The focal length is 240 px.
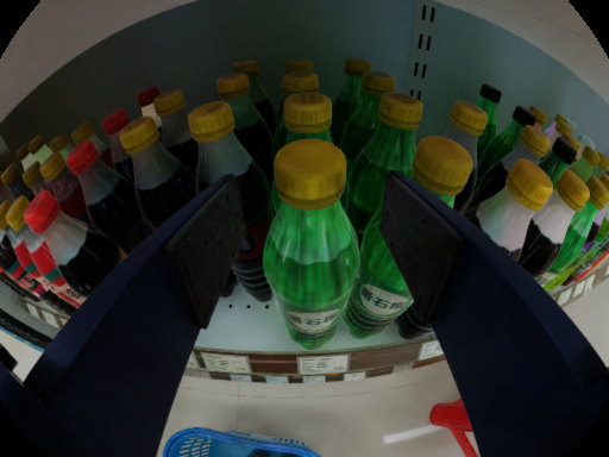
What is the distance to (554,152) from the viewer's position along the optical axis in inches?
5.42

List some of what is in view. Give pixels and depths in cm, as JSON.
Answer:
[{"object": "small green bottle", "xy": [311, 271], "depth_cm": 11.5}]

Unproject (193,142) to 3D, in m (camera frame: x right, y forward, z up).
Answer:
(-0.105, 0.200, 0.081)

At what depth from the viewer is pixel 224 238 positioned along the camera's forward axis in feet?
0.23

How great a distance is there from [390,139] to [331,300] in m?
0.11

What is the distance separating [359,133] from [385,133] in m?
0.06

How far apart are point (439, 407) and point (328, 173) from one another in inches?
34.42

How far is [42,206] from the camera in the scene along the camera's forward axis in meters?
0.09

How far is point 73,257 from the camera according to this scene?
0.377ft

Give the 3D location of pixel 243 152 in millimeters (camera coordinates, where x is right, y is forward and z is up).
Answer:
(-42, 157, 52)

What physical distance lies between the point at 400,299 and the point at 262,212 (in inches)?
4.74

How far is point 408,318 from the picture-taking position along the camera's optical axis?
0.740 ft

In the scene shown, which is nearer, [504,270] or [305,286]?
[504,270]

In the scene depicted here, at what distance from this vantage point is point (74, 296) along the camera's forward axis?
0.16m

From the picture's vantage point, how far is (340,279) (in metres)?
0.12

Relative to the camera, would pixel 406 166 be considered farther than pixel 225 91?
No

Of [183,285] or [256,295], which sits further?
[256,295]

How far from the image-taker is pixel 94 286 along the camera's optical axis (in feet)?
0.43
